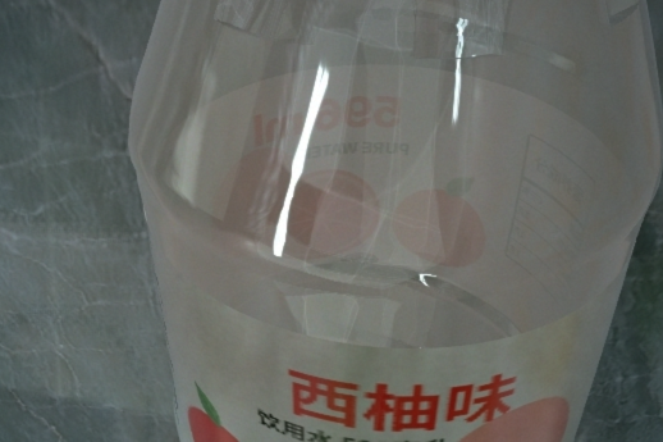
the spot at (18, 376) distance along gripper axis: 65 millimetres
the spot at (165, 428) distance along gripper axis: 66 millimetres
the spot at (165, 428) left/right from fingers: Left by 43 millimetres
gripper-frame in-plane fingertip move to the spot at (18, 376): Left by 79 millimetres, down by 52 millimetres
